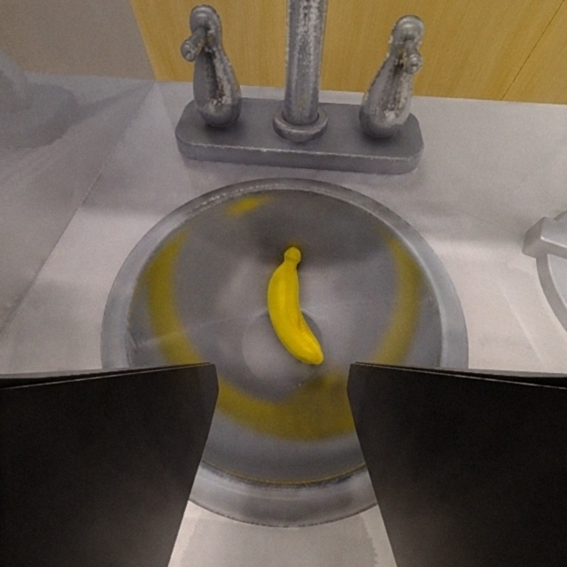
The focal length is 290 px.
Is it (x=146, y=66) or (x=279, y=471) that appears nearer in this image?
(x=279, y=471)

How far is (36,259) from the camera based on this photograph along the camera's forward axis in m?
0.137

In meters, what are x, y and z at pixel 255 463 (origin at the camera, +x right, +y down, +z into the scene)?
(-0.011, 0.071, 0.116)

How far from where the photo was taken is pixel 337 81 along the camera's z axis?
0.632 meters

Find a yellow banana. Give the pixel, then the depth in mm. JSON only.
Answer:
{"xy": [286, 310], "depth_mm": 175}

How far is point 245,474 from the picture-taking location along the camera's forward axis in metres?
0.102

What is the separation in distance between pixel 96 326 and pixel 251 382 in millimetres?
86

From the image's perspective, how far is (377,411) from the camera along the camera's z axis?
0.204ft

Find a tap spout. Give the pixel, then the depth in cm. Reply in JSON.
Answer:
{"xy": [303, 54], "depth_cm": 14.0}

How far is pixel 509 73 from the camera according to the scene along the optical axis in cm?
58.9

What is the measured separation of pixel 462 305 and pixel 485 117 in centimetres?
16.1

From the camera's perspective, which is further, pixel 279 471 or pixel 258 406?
pixel 258 406

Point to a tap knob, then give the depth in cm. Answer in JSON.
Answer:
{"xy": [213, 81], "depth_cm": 15.6}

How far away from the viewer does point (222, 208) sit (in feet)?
0.542

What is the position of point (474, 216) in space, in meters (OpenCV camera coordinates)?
(0.105, -0.037, 0.160)

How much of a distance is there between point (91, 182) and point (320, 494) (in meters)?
0.191

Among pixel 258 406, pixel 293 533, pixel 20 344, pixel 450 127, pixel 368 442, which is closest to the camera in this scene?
pixel 368 442

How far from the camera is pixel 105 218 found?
0.157 meters

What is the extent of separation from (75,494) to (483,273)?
0.165m

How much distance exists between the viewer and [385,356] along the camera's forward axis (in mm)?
155
